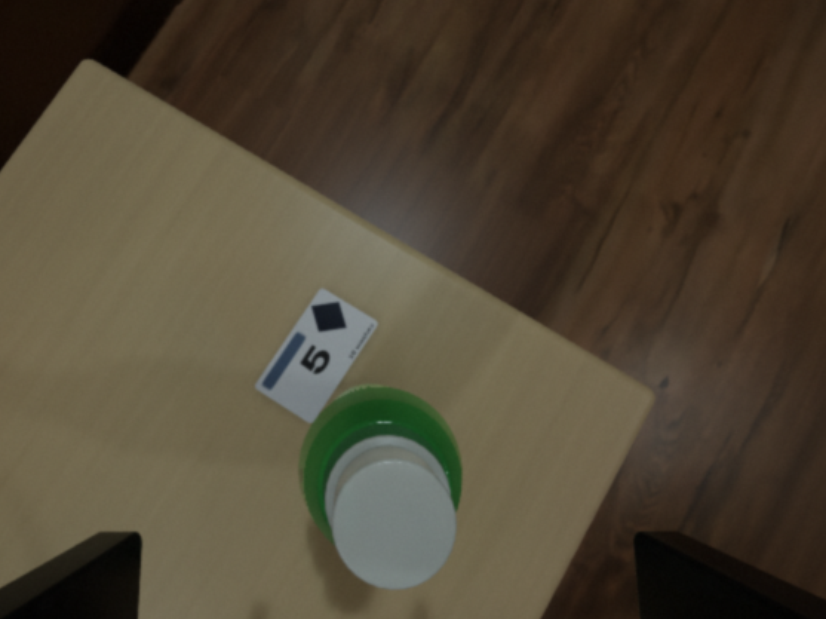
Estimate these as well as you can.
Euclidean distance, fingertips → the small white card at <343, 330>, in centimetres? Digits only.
23.8
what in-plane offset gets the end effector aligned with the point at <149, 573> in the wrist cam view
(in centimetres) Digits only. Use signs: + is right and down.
-14.5, 8.9
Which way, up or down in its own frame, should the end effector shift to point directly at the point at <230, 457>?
down
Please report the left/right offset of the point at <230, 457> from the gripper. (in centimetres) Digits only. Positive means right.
-9.3
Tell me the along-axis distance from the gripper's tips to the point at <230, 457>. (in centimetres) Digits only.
23.0
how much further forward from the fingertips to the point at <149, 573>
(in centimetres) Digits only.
23.1
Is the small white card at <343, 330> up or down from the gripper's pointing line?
up
